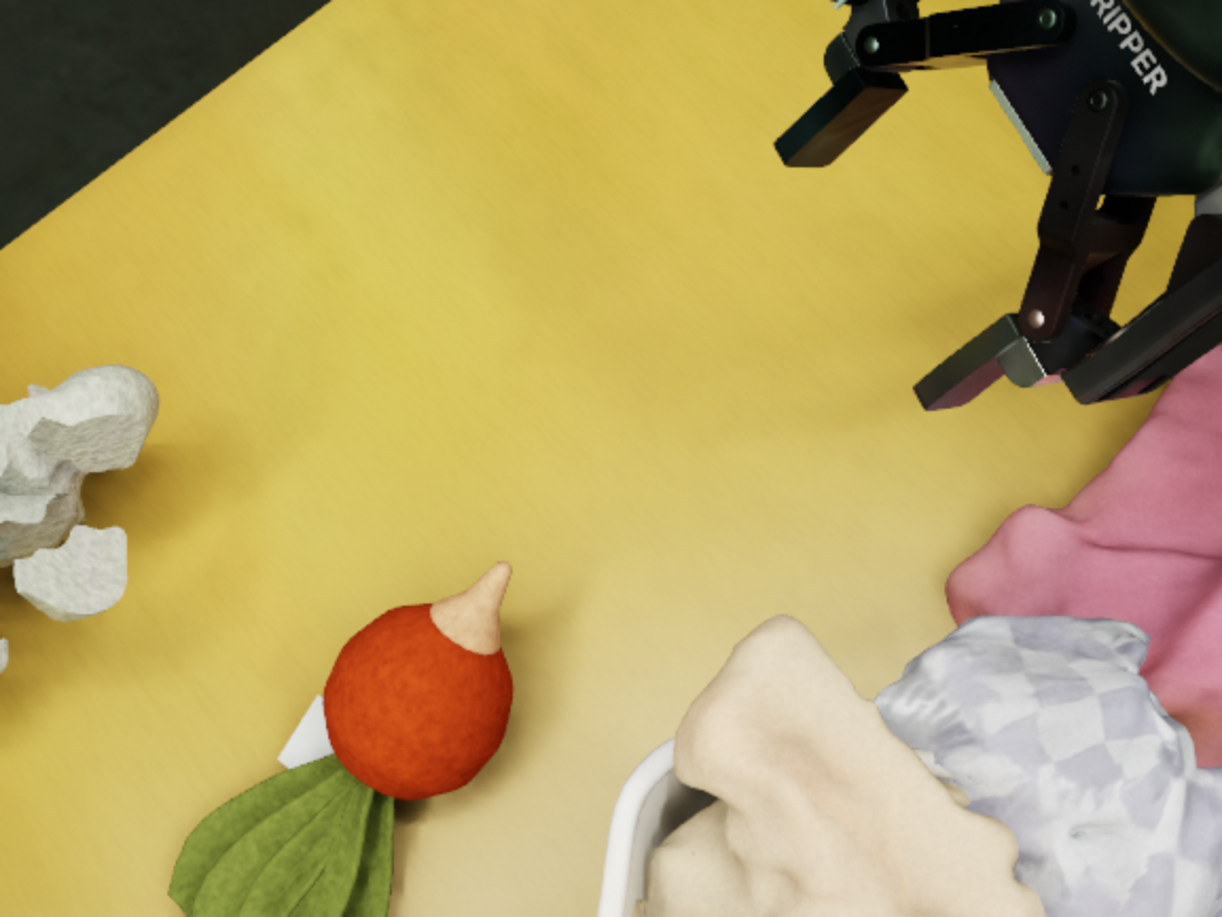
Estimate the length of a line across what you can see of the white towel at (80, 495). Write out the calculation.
Physical size: about 8.3 cm
Edge pixels: (80, 370), (80, 618)
Size in pixels = 618 - 370 = 248 px
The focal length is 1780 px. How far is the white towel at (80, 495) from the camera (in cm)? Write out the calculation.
Depth = focal length * physical size / size in pixels = 1780 * 8.3 / 248 = 59.6 cm
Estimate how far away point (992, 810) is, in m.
0.470
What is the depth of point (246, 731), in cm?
66.1
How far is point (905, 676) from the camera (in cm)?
50.1
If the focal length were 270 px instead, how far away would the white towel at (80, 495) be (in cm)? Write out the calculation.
Depth = focal length * physical size / size in pixels = 270 * 8.3 / 248 = 9.0 cm
